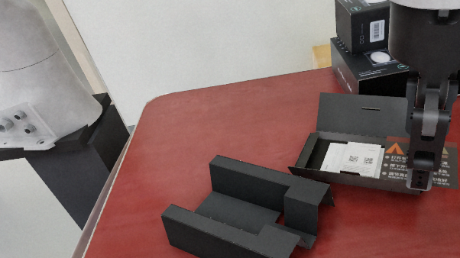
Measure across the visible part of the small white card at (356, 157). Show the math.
Real span ≈ 4.9 cm
Endpoints: (343, 156), (377, 161)
Span in the image = √((377 − 343)² + (161 − 156)²) = 34 px
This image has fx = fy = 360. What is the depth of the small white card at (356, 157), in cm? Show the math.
Depth = focal length × real span / span in the image = 360 × 4.9 / 34 = 51.9 cm
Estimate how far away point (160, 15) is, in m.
1.760
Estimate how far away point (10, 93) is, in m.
0.636
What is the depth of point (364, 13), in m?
0.610
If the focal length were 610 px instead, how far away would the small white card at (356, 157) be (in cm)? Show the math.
Depth = focal length × real span / span in the image = 610 × 4.9 / 34 = 87.9 cm
